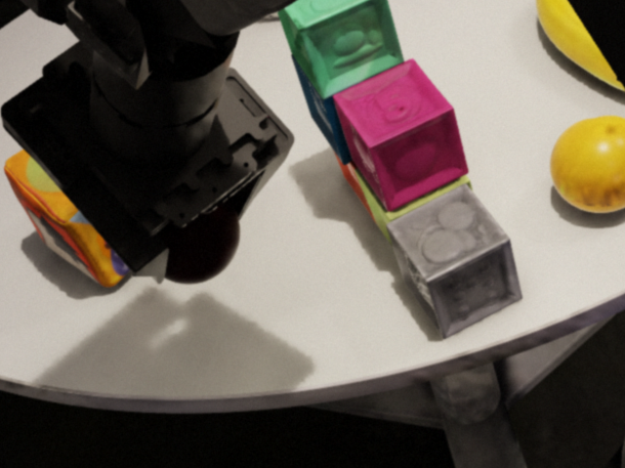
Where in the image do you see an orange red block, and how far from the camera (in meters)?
(355,181), 0.868 meters

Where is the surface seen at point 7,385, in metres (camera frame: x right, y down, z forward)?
(-0.195, 0.097, 0.844)

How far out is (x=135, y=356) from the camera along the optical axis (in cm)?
82.4

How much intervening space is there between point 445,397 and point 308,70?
2.747 feet

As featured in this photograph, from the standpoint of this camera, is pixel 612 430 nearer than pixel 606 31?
No

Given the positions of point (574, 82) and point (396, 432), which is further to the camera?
point (396, 432)

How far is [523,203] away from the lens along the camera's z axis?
2.713ft

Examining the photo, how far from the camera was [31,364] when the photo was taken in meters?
0.843

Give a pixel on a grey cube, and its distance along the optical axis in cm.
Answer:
(447,236), 75.1 cm

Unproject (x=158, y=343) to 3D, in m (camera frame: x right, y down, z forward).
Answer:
(-0.097, 0.069, 0.827)

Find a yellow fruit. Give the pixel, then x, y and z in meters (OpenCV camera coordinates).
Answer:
[587,151], at (0.161, -0.049, 0.773)

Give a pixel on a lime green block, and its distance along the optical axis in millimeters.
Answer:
(375,203), 824 millimeters

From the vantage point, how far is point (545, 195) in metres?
0.827

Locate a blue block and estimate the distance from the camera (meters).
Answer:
(332, 130), 0.792 meters

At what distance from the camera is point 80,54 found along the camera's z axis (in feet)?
2.054

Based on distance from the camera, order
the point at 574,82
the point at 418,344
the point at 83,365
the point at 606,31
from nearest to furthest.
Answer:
the point at 606,31 → the point at 418,344 → the point at 83,365 → the point at 574,82

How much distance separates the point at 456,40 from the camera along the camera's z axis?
0.951m

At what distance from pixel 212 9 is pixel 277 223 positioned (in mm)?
453

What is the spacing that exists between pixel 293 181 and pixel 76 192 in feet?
0.944

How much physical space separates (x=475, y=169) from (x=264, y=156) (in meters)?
0.251

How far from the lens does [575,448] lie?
1548mm

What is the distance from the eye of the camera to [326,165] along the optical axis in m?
0.897

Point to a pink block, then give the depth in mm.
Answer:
(398, 126), 749 mm
